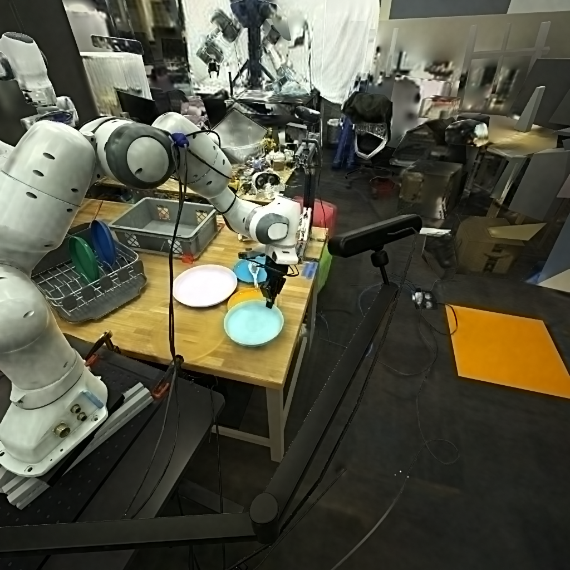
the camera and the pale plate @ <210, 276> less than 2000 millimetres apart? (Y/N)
Y
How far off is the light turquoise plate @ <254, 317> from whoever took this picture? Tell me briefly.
Close to 1043 millimetres.
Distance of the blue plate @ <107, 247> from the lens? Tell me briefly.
Somewhere near 1256 millimetres.
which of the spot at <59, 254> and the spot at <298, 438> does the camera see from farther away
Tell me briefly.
My answer is the spot at <59, 254>.
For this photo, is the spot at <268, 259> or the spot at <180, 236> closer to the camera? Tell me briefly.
The closer one is the spot at <268, 259>.
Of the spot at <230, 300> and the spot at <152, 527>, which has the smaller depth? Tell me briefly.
The spot at <152, 527> is nearer.
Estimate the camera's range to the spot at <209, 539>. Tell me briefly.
289 millimetres or so.
